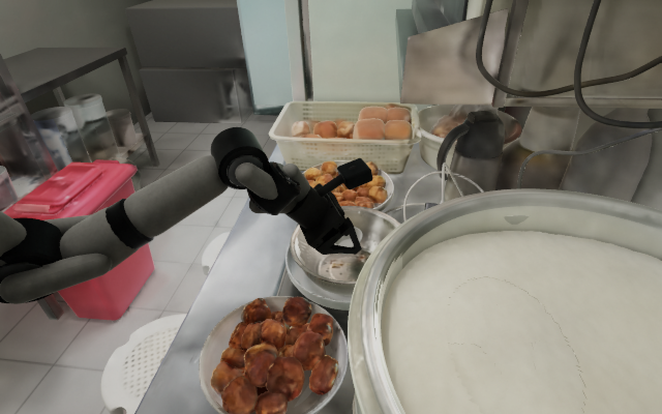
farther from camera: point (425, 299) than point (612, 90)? no
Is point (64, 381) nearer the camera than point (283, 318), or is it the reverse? point (283, 318)
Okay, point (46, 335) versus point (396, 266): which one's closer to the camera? point (396, 266)
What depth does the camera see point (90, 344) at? around 1.61 m
